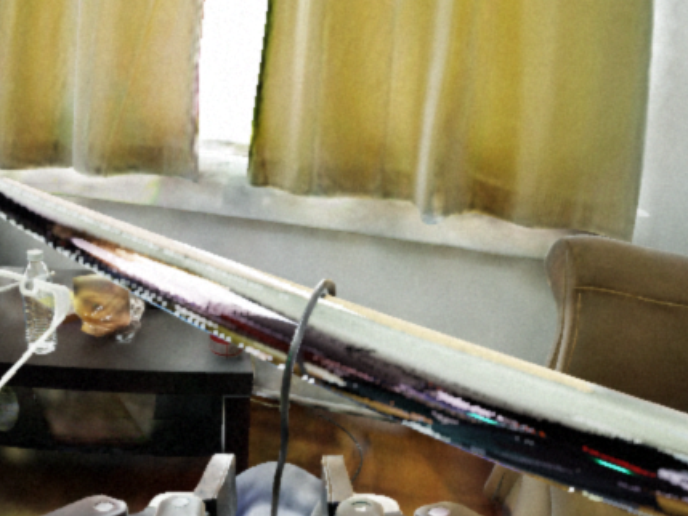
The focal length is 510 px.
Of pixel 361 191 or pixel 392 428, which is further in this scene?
pixel 392 428

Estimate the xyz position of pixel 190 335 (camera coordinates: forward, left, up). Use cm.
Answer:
(102.9, 31.9, -16.3)

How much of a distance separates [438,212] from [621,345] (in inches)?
19.25

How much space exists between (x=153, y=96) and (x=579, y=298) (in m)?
1.17

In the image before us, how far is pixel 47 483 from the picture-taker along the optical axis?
1048 millimetres

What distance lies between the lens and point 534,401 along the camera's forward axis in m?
0.10

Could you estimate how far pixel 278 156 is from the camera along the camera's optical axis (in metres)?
1.27

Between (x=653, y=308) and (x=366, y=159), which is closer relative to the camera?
(x=653, y=308)

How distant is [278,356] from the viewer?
133 millimetres

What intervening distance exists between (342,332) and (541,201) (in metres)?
1.17

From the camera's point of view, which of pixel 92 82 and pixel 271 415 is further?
pixel 271 415

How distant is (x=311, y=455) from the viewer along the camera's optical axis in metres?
1.38

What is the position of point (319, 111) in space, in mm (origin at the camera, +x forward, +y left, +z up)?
(1143, 53, 336)

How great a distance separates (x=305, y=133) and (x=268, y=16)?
1.059 feet

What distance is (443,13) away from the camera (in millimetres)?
1051

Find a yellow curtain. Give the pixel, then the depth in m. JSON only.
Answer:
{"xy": [531, 85], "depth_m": 1.109}

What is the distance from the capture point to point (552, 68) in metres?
1.07

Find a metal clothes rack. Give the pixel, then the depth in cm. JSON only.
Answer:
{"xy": [469, 391], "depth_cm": 10.5}

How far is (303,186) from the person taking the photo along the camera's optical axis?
3.951 ft
